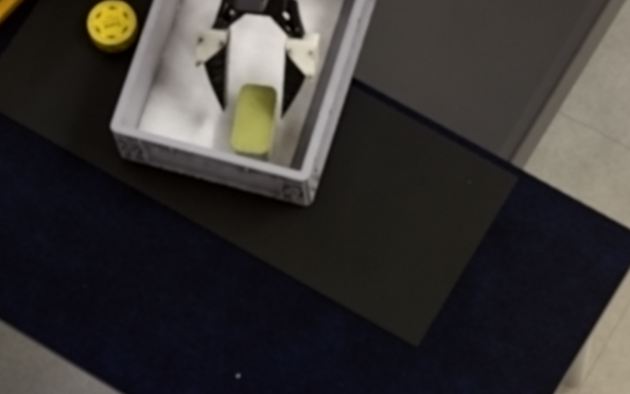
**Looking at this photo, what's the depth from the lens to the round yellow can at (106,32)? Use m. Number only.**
3.60

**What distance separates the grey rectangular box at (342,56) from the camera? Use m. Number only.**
3.48

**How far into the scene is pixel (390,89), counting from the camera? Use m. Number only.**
4.11

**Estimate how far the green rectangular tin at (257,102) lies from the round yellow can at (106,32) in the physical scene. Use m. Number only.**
0.26

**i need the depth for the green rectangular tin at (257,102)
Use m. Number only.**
3.52

